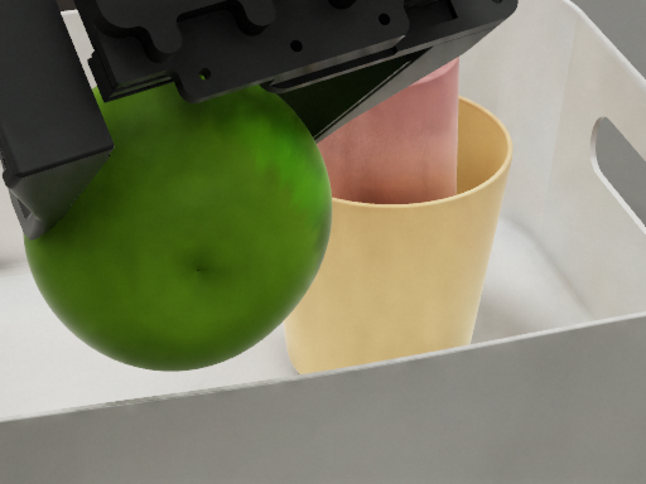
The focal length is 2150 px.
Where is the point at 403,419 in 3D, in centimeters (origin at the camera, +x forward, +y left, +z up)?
(54.5, -2.0, -4.5)

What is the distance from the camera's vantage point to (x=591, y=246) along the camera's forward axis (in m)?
0.698

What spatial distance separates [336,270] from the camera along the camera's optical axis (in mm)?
628

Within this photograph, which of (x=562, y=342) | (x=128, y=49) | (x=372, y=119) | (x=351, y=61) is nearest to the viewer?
(x=128, y=49)

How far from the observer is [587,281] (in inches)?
27.62

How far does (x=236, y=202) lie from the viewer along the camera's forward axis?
46.2 cm

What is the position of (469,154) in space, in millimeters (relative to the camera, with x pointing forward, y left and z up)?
(668, -46, 27)

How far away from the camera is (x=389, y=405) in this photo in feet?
1.773

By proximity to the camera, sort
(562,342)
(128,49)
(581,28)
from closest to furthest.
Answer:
(128,49), (562,342), (581,28)

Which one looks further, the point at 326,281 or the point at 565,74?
the point at 565,74

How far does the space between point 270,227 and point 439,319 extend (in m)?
0.184

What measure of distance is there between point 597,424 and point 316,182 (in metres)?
0.133

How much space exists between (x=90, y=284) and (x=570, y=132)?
280 mm

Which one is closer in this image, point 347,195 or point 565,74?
point 347,195

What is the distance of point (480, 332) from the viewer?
693mm

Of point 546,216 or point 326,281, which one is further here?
point 546,216

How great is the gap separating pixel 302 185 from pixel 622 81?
223mm

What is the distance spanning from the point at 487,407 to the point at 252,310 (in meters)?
0.102

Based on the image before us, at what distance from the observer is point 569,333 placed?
54.5 cm

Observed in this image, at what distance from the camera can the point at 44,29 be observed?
0.413 meters

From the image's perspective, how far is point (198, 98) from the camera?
0.402 meters

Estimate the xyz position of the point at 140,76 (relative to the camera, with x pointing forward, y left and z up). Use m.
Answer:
(0.398, 0.034, 0.031)

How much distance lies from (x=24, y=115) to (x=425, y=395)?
6.70 inches
